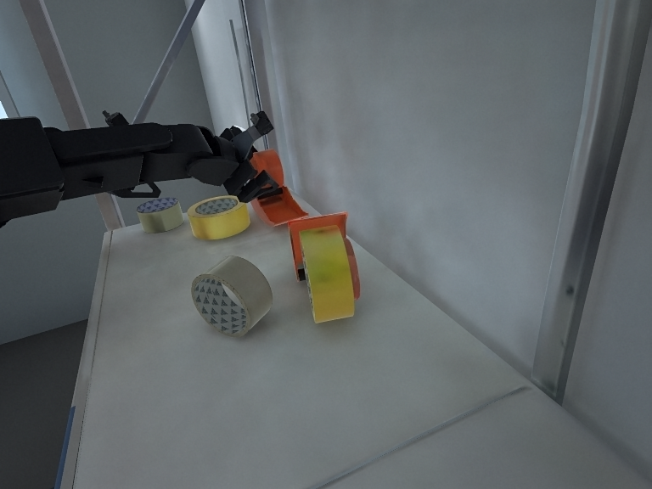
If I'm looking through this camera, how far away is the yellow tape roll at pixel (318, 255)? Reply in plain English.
It's roughly 434 mm from the lens.
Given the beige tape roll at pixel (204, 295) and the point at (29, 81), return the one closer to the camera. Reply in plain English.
the beige tape roll at pixel (204, 295)
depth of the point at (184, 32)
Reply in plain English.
774 mm.
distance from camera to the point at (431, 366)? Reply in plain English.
Close to 409 mm.
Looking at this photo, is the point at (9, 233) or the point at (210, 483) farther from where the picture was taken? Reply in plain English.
The point at (9, 233).
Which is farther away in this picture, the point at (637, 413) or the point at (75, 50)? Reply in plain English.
That's the point at (75, 50).
